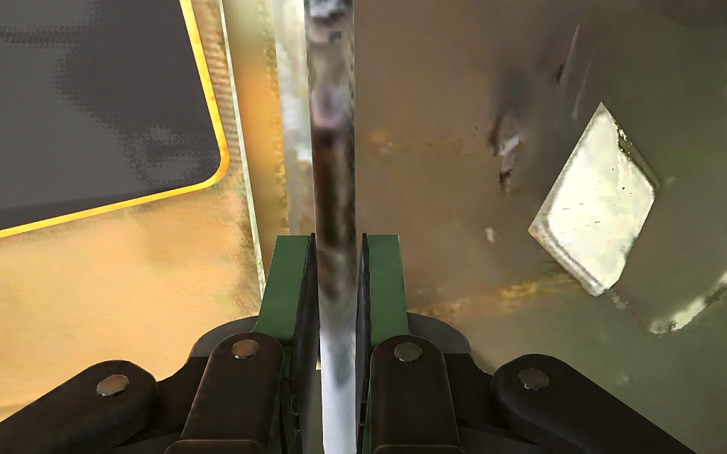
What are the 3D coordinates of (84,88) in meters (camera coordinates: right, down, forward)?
(-0.074, -0.037, 0.149)

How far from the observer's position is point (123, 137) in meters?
0.158

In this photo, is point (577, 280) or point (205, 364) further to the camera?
point (577, 280)

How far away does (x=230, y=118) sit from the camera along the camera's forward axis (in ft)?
0.560

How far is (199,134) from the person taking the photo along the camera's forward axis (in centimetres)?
16.2

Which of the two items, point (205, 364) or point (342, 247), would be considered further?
point (342, 247)

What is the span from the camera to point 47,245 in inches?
6.95

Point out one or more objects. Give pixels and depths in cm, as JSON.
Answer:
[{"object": "flat white slab", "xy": [614, 198], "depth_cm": 117.4}]

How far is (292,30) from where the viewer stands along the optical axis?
0.178 m

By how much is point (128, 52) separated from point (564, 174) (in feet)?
3.588

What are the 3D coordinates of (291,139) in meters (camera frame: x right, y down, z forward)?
(-0.025, -0.030, 0.194)

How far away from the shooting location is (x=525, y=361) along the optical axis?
87 mm

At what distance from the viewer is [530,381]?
0.270ft

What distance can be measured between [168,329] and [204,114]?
86 millimetres

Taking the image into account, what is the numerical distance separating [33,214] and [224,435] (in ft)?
0.398

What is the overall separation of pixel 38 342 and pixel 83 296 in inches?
0.98

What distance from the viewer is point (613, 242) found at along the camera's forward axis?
122.3 cm
